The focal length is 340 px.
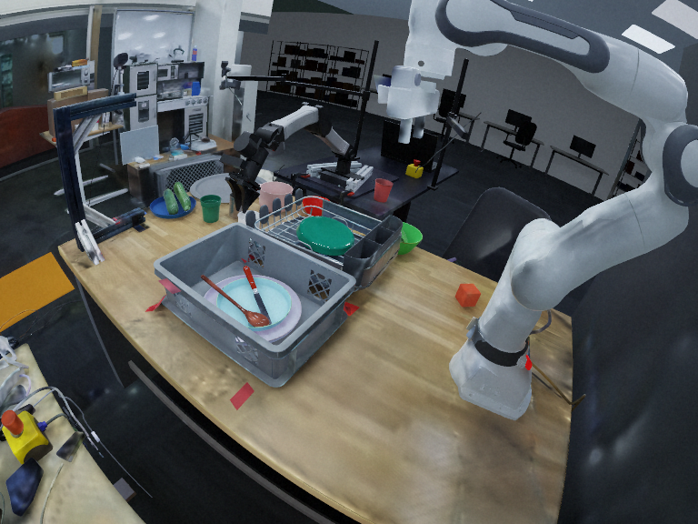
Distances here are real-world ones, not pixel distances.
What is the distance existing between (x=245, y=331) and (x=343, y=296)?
0.802 feet

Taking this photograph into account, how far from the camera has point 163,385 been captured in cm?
115.5

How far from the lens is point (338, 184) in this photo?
145.9 cm

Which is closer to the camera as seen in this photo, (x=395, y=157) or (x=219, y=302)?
(x=219, y=302)

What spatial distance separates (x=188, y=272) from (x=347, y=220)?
54.2cm

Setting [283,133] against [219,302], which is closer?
[219,302]

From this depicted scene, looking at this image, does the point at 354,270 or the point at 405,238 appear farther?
the point at 405,238

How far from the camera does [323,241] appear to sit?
3.194 ft

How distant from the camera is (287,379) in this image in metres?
0.643

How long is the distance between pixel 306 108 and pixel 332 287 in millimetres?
665

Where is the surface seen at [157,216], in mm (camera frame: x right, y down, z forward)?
(-684, -164, 1072)

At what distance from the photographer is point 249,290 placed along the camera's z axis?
849mm

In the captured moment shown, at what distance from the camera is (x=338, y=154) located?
142.2cm

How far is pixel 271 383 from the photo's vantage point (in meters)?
0.628

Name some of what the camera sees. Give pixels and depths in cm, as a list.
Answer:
- grey plastic bin (280, 363): 61.6 cm
- dark grey holder (389, 227): 105.0 cm
- green plate (310, 233): 98.6 cm
- green cup (212, 211): 108.2 cm

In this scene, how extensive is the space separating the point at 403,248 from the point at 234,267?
0.543 metres

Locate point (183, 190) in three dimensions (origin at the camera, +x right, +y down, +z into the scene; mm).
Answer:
(-639, -275, 1180)

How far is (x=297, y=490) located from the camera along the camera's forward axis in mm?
936
